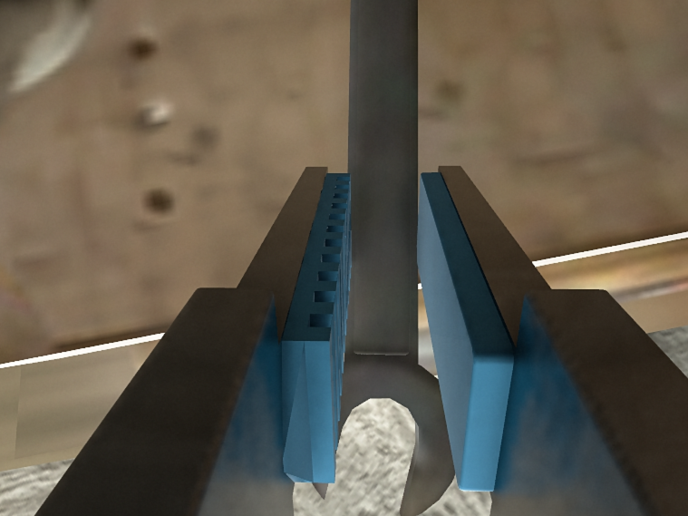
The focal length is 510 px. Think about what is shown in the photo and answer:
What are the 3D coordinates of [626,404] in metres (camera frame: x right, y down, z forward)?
(0.014, 0.007, 0.026)

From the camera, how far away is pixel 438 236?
6.0 cm

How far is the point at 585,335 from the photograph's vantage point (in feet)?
0.102

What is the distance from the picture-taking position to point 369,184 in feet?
0.291

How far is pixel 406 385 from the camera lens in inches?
3.35

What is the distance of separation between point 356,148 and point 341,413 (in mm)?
46

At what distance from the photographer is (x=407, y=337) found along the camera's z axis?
8.6 cm

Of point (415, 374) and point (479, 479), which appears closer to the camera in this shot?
point (479, 479)

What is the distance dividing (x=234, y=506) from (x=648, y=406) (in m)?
0.022

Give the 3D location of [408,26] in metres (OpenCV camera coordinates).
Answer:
(0.012, -0.042, 0.093)

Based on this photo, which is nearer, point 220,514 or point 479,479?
point 220,514

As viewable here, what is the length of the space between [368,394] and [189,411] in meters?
0.062

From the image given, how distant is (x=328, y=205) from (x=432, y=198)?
0.57 inches

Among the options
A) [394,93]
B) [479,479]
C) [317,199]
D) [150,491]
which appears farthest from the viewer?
[394,93]

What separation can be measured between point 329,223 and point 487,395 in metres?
0.030

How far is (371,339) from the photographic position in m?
0.085

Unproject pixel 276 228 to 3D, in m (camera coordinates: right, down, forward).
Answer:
(-0.008, -0.003, 0.061)

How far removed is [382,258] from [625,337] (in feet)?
0.187

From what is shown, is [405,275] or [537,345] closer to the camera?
[537,345]

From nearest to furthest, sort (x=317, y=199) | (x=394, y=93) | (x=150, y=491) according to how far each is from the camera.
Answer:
(x=150, y=491), (x=317, y=199), (x=394, y=93)

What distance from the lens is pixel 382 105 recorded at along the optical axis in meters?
0.090

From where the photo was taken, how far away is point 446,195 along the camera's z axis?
0.072 metres

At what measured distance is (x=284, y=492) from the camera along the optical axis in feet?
0.139
